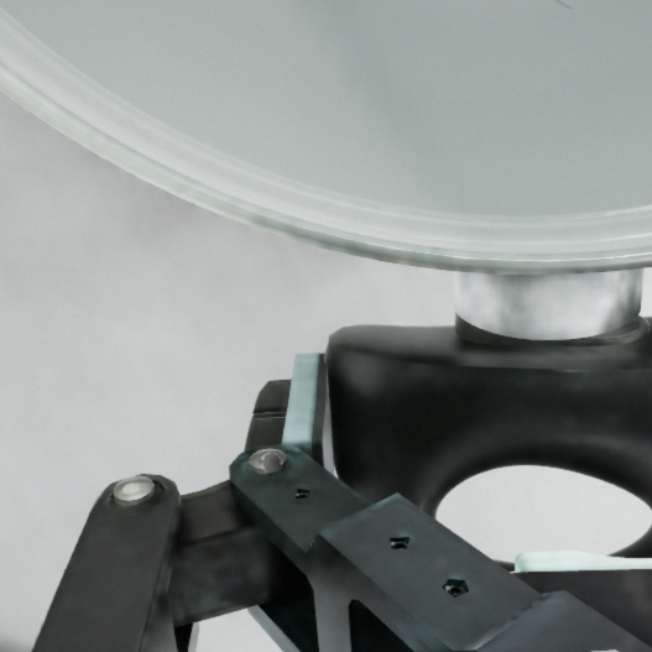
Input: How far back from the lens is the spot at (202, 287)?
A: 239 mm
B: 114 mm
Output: A
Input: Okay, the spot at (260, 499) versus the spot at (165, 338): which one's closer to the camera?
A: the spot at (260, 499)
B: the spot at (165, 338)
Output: A
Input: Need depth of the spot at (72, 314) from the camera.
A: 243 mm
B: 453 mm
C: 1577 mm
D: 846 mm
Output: A
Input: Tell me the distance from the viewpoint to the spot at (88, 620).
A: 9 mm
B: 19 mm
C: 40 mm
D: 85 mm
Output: D
